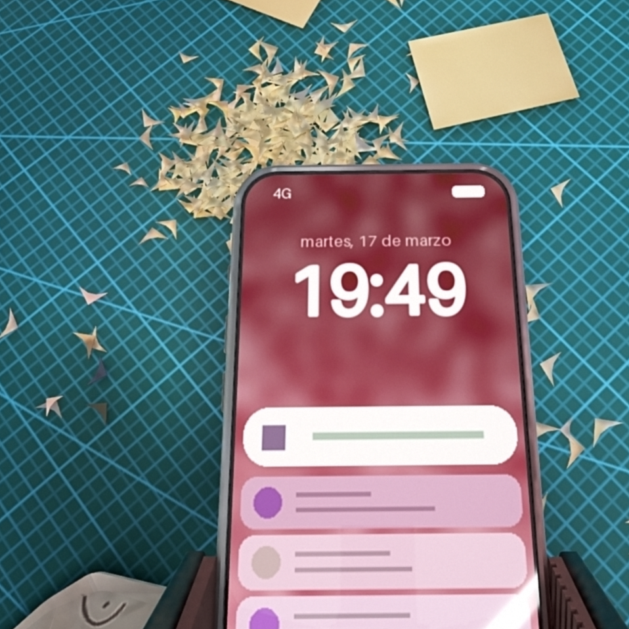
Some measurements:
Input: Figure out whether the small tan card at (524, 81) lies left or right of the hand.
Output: Right
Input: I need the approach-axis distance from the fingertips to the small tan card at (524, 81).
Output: 0.117 m
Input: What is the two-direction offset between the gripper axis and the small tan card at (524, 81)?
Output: Right: 0.057 m / up: 0.125 m
